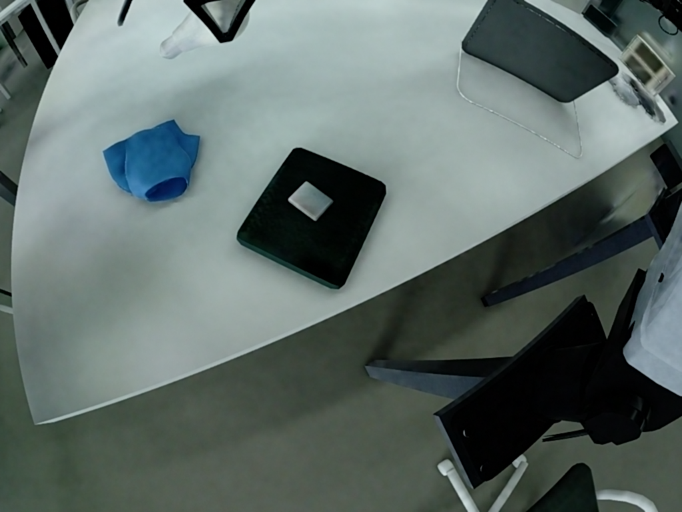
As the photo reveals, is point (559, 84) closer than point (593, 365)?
No

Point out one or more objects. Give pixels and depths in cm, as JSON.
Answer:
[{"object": "blue cloth", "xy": [161, 154], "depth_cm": 23.5}]

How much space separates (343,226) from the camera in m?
0.23

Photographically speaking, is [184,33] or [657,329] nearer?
[657,329]

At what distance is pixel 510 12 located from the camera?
259mm

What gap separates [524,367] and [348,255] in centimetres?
17.4

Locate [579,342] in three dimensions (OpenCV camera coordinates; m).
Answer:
(0.229, 0.083, 0.213)

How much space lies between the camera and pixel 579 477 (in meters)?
0.42

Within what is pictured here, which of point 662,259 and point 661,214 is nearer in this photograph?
point 662,259

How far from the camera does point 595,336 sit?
0.712ft

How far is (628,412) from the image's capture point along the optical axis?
0.274 ft

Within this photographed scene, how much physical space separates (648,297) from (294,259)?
22.4 centimetres

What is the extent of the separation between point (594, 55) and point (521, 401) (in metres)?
0.46

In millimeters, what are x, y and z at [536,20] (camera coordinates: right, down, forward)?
(264, -318, 249)

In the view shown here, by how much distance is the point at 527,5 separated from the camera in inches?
9.16

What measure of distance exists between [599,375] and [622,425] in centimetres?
3.4

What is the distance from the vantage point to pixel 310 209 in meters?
0.23

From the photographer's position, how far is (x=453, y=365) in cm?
37.9
